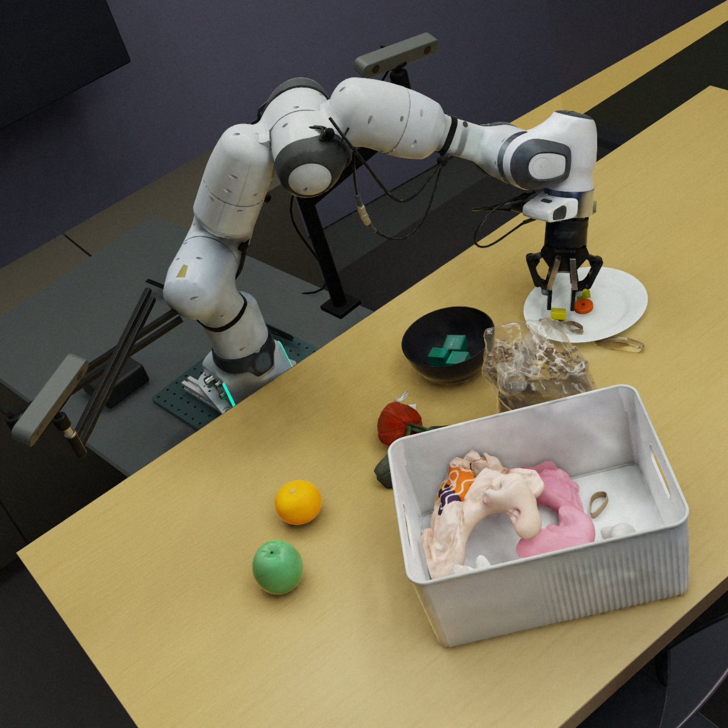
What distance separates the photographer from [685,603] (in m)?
1.543

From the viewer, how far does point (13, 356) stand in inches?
104.41

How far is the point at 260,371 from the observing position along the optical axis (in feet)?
7.011

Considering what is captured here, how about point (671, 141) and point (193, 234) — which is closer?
point (193, 234)

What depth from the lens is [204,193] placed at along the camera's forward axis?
6.125 ft

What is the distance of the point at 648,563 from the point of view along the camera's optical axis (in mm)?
1496

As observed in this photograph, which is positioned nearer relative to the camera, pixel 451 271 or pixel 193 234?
pixel 193 234

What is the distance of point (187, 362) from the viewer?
8.074 feet

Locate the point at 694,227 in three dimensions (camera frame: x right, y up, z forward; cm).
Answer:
(64.5, 26.7, 218.7)

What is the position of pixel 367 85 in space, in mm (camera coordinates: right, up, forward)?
(6, 439, 1760)

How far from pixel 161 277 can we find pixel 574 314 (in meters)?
1.122

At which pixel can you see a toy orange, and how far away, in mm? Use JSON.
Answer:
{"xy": [290, 498], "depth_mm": 1812}

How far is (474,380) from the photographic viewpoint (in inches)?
79.08

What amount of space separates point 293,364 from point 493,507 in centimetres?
76.7

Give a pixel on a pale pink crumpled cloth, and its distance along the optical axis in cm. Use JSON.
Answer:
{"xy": [493, 489], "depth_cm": 161.6}

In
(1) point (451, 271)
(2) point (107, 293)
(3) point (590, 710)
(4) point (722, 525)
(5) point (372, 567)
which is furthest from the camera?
(2) point (107, 293)

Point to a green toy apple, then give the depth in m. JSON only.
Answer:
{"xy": [268, 562], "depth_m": 1.701}

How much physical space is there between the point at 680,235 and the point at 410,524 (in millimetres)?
894

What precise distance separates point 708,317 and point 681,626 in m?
0.649

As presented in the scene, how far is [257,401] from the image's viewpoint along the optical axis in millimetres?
2120
